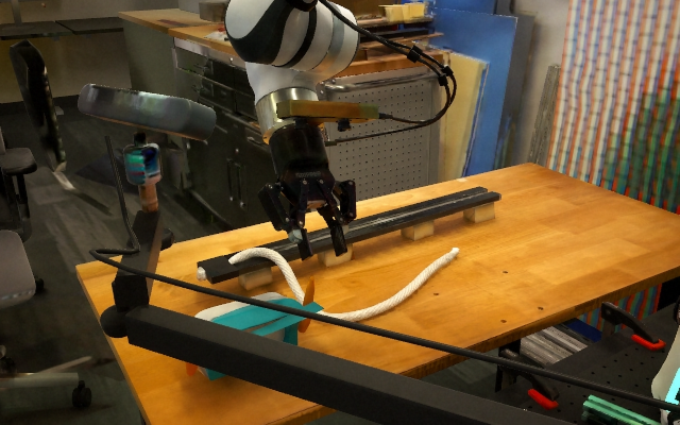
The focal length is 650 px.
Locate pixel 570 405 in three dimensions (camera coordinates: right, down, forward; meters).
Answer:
(0.299, 0.251, 0.850)

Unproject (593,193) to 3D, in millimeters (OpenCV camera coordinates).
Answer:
(614, -45, 1586)

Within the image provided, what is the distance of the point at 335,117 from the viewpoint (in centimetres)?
82.8

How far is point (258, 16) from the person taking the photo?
764 mm

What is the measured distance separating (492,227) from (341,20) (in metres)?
0.729

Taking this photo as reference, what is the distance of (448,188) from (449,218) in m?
0.191

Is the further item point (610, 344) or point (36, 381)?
point (36, 381)

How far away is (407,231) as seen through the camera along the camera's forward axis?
1352mm

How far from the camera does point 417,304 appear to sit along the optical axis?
111.2cm

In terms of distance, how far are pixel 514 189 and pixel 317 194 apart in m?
0.882

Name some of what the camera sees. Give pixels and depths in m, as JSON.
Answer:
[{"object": "long black rail", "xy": [417, 224], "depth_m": 1.312}, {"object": "white rope", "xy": [368, 312], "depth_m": 1.065}]

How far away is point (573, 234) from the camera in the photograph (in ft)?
4.495

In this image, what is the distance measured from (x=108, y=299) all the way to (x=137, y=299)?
666 millimetres

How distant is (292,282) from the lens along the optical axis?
109.9cm

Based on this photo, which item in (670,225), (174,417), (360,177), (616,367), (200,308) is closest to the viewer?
(174,417)

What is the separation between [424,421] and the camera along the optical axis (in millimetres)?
418

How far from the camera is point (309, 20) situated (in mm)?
796

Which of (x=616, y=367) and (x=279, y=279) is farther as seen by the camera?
(x=279, y=279)
